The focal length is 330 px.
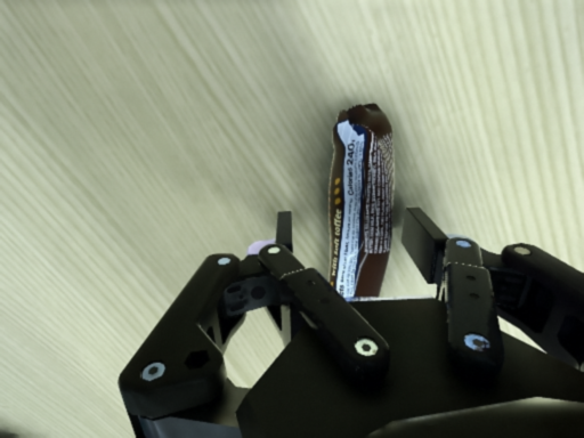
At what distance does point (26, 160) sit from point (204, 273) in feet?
0.429

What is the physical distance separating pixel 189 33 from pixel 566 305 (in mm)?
174

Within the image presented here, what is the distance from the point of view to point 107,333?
21.3cm

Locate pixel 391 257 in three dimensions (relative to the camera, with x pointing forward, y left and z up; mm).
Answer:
(189, -58, -22)

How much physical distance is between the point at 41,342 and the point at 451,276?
9.99 inches

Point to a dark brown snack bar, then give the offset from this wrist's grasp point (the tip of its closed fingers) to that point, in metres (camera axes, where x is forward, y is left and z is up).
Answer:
[371, 148], offset (-0.034, -0.005, 0.032)

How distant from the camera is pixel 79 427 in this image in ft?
0.822

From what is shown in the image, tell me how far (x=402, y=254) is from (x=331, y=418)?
13.6 cm

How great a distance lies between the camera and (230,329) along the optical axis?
0.385 feet

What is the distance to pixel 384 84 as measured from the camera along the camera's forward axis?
15.2cm

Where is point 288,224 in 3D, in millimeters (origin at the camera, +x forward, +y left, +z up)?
(148, 2, -2)

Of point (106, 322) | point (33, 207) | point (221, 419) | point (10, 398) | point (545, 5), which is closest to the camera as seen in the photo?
point (221, 419)

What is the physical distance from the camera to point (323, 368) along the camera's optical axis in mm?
77

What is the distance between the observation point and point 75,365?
8.85 inches

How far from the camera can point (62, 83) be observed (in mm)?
153

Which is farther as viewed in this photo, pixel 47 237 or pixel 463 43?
pixel 47 237

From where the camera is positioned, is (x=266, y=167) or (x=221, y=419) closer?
(x=221, y=419)

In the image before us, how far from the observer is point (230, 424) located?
0.072 m
